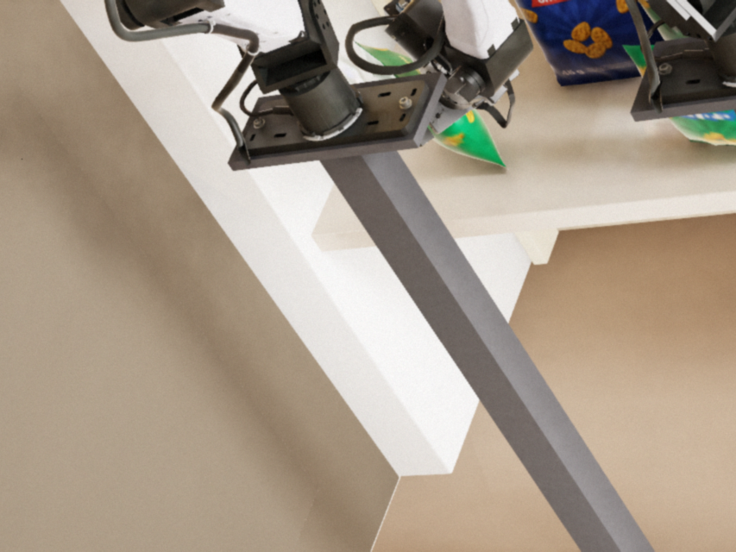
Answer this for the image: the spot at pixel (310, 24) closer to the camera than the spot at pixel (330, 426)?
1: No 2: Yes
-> 2
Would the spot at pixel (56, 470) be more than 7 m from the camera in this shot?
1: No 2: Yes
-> 1
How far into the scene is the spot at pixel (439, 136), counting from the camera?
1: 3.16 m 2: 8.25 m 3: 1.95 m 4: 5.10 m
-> 1
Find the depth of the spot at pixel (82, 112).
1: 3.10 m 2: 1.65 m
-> 1
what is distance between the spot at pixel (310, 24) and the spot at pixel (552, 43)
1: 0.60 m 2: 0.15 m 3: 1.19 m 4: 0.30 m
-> 1
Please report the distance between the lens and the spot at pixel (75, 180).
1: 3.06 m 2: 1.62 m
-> 1
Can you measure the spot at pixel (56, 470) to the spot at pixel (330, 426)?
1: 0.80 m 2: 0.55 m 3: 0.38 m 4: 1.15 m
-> 2
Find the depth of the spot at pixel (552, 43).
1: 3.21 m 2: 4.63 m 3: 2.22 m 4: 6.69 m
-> 1
